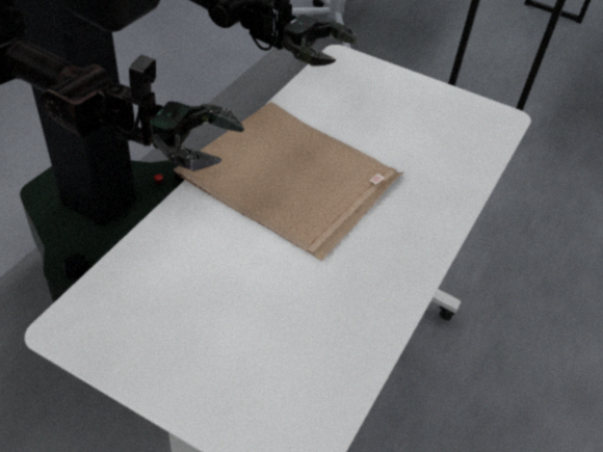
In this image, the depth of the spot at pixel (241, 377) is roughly 1.21 m.
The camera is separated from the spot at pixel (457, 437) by 2.03 m.
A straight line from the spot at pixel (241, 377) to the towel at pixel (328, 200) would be 0.47 m long.
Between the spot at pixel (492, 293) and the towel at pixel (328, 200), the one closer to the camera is the towel at pixel (328, 200).
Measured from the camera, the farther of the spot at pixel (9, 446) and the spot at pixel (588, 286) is the spot at pixel (588, 286).
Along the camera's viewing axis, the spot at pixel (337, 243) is 1.44 m out.
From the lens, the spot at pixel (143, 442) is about 1.95 m away.
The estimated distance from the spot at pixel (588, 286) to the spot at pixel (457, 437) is 0.83 m.
